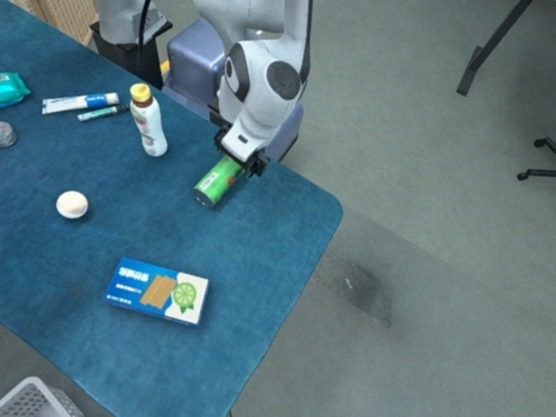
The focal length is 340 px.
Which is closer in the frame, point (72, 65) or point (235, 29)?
point (235, 29)

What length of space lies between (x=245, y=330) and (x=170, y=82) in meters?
0.949

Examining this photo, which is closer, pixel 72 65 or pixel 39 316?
pixel 39 316

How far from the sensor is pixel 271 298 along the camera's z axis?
805 mm

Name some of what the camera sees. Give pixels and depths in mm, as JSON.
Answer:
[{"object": "teal marker", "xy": [111, 111], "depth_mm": 975}, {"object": "blue cookie box", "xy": [170, 301], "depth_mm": 720}, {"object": "white bottle", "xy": [148, 117], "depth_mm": 810}, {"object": "green can", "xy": [202, 189], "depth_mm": 838}, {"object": "white ball", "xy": [74, 202], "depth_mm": 782}]

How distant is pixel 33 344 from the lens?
690mm

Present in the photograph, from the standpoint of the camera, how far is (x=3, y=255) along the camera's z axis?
76.1cm

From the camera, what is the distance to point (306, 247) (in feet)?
2.888

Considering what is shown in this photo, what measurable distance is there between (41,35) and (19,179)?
54.7 cm

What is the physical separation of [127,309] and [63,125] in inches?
21.88

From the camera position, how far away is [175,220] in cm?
86.2

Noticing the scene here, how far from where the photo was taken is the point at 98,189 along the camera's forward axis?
2.853 ft

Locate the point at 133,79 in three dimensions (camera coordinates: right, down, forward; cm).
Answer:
(-44.7, -39.9, 106.0)

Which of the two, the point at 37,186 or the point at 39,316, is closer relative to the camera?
the point at 39,316

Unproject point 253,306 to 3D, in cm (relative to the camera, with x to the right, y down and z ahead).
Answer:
(-5.7, 22.5, 79.0)

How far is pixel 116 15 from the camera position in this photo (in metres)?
1.041

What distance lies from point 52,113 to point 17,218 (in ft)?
1.074

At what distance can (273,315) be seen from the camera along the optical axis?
78.7cm
